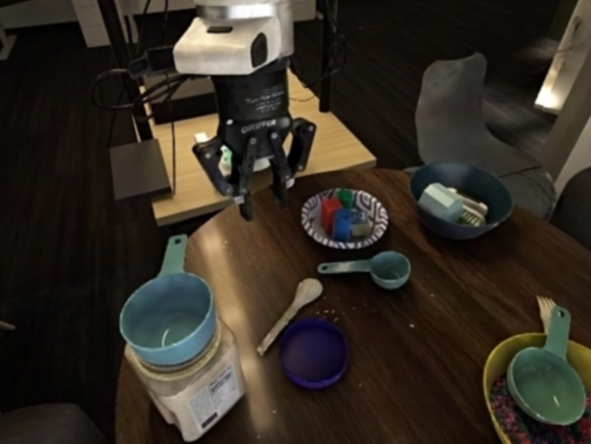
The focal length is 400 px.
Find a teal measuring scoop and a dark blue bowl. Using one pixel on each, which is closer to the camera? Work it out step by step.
Teal measuring scoop: at (389, 276), depth ≈ 64.5 cm
Dark blue bowl: at (502, 197), depth ≈ 71.4 cm
Comparison: 64.5 < 71.4
Answer: teal measuring scoop
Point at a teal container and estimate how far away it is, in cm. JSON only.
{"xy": [176, 315], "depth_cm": 44.6}
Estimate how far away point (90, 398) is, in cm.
155.4
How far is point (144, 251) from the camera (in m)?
2.121
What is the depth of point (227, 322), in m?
0.591
